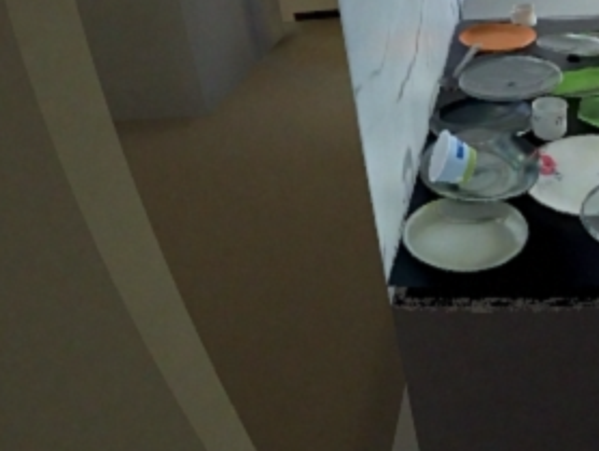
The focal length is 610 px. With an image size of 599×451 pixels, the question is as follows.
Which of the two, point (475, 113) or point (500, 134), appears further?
point (475, 113)

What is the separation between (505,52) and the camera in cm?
145.5

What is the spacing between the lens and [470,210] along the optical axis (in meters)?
0.969

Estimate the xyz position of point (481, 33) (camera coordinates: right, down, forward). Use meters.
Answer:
(0.509, -0.542, 1.617)

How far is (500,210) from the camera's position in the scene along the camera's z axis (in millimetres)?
942

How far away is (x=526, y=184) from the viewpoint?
37.87 inches

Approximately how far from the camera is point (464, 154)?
96.9 cm

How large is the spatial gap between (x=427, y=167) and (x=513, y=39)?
702mm

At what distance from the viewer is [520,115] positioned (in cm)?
119.1

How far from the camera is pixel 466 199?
0.955m

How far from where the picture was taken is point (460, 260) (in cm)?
87.8

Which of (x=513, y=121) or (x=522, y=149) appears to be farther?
(x=513, y=121)

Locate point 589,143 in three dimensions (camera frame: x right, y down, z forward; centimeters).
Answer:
(53.6, -14.6, 104.0)

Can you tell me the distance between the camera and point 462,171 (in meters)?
0.975

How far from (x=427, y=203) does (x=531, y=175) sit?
18.5 centimetres

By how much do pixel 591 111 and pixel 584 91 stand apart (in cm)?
10.3

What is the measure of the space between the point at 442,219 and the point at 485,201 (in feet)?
0.254

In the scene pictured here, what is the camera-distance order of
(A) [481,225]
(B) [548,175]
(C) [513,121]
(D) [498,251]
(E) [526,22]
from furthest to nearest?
(E) [526,22] → (C) [513,121] → (B) [548,175] → (A) [481,225] → (D) [498,251]

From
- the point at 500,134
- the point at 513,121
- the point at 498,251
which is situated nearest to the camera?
the point at 498,251

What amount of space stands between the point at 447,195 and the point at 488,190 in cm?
7.5

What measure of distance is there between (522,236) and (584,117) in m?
0.417

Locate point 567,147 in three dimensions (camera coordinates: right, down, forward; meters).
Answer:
(0.493, -0.138, 1.047)

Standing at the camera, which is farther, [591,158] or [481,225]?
[591,158]
